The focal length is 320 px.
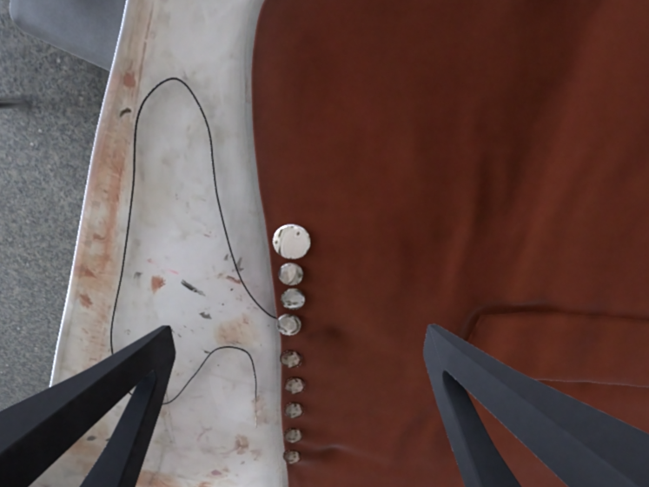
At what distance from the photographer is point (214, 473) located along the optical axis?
0.852ft

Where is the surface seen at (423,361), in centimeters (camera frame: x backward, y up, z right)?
(-20.6, -7.0, 5.8)

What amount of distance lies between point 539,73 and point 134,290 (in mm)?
232

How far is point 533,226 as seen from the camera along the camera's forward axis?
0.567ft

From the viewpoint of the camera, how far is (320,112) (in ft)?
0.45

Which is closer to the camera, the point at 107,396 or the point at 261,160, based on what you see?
the point at 107,396

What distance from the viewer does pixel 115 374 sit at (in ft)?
0.26

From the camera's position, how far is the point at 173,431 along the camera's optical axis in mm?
236

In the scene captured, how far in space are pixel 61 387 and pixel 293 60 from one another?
13.2 cm

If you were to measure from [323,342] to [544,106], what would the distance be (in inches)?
6.49

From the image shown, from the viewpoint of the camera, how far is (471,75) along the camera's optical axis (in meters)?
0.14

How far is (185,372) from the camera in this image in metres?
0.21

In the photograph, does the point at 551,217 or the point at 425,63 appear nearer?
the point at 425,63

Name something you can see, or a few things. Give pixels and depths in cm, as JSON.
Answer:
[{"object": "shiny round disc", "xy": [288, 243], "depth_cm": 16.2}]

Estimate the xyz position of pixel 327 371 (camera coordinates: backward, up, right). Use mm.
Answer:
(-207, -78, 0)

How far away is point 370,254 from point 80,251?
0.529 feet

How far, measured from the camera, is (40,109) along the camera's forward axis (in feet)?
2.69

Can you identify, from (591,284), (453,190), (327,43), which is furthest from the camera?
(591,284)
